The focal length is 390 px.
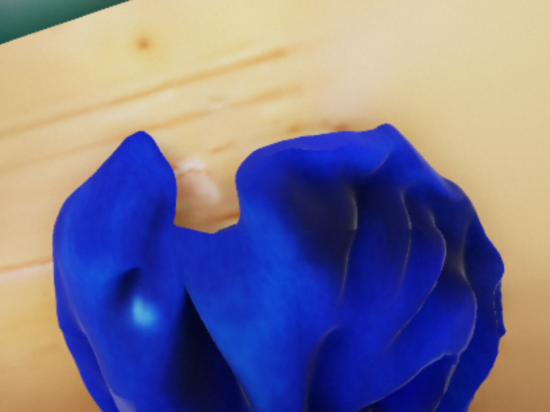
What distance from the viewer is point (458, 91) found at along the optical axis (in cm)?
14.5

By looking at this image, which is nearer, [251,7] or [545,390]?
[251,7]

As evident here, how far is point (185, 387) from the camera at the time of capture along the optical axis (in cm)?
10.0

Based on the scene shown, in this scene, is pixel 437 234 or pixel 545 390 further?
pixel 545 390

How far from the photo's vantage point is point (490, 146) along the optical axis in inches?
6.06

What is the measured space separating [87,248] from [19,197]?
0.060 meters

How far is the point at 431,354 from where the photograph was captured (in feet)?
0.372

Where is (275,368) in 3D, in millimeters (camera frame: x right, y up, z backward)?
(-2, -35, -97)

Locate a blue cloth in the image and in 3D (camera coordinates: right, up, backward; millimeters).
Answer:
(183, 328), at (-27, -32, -109)

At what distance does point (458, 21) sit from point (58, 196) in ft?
0.524

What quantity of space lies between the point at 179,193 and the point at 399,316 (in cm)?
8.6

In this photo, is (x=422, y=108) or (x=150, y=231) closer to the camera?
(x=150, y=231)

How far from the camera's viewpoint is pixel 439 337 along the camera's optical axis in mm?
114

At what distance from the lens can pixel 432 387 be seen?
0.122m

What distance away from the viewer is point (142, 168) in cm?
13.2

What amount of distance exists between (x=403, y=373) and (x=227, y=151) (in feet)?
0.282

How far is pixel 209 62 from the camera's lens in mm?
133

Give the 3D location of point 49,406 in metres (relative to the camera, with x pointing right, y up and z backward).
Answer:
(-0.107, -0.091, -0.183)
